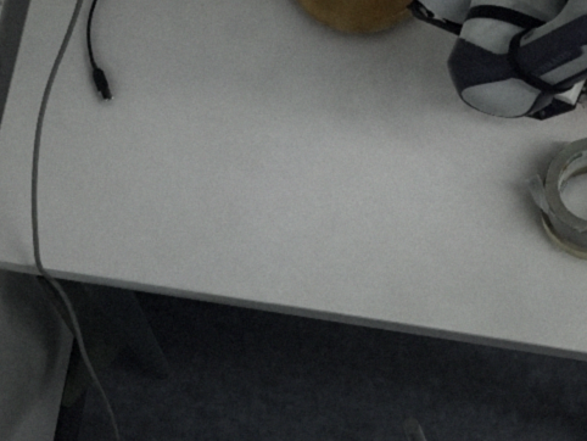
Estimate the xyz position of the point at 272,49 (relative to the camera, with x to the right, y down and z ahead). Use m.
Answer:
(-0.022, -0.179, 2.747)

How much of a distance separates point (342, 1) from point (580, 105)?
0.887 ft

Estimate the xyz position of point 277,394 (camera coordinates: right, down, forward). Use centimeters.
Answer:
(-2.1, 22.4, 339.3)

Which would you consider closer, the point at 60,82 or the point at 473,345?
the point at 60,82

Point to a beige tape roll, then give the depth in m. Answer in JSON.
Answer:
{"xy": [569, 247], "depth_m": 2.619}

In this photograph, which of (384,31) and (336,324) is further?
(336,324)

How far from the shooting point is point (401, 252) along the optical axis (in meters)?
2.662

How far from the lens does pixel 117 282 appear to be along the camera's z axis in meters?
2.696

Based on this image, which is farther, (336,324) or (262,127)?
(336,324)

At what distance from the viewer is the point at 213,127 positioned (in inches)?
107.36

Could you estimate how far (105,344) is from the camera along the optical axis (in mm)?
3267

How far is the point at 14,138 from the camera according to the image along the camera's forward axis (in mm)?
2748

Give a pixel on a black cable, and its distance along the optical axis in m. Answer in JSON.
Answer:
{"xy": [107, 95], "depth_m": 2.745}

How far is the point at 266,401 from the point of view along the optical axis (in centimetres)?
339.2

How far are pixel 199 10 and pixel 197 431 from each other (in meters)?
0.793

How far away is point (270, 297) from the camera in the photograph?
266.3cm

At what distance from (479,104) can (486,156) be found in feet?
1.068

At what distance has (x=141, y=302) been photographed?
345.1 centimetres

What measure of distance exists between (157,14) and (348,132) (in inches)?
9.68
